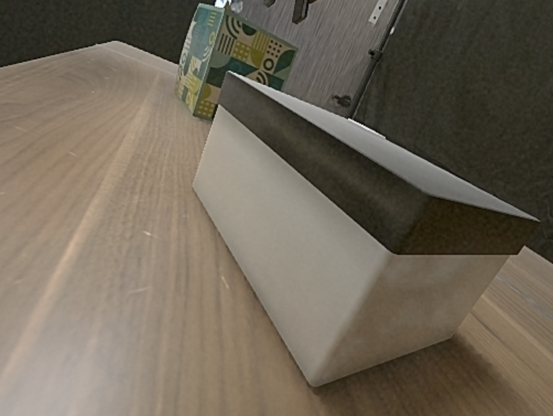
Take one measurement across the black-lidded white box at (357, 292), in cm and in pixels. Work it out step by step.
True size ≈ 14.8 cm
Edge pixels: (209, 216), (447, 339)
Apparent size = sqrt((447 - 209)^2 + (339 - 216)^2) = 268 px
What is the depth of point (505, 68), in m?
0.687
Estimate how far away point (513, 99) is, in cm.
67.2
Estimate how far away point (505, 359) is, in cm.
19.2
